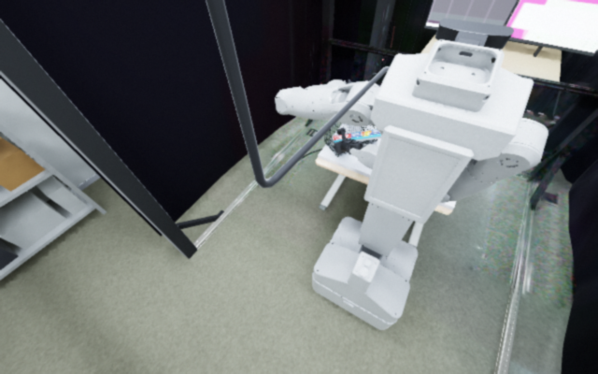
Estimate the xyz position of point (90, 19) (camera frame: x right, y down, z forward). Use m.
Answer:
(-0.790, -0.634, 0.926)

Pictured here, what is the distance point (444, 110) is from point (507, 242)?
186.7cm

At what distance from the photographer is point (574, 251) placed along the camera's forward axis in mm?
1612

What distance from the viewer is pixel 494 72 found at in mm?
439

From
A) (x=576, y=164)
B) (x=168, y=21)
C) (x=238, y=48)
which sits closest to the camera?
(x=168, y=21)

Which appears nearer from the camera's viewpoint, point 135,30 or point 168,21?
point 135,30

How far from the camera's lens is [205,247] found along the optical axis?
1.841 meters

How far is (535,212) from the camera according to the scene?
191.2 cm

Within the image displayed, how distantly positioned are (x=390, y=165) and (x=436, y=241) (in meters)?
1.486

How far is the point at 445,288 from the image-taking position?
1594 mm

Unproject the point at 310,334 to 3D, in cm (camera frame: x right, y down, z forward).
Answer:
(7.0, 87.9, 146.4)

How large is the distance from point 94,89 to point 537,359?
2582 mm

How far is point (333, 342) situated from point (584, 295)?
143.0 centimetres

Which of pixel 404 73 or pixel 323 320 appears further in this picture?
pixel 323 320

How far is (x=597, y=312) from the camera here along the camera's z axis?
1210 mm

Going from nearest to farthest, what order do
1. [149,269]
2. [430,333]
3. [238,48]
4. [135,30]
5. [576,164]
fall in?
1. [135,30]
2. [430,333]
3. [238,48]
4. [149,269]
5. [576,164]

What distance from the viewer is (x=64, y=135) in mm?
893

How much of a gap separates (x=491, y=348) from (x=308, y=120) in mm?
2281

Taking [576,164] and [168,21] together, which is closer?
[168,21]

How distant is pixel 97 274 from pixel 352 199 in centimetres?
197.9

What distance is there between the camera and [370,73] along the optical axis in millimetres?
2798

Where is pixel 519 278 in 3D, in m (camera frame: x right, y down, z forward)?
(1.400, 0.580, 1.559)

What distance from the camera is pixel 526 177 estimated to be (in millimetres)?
2094
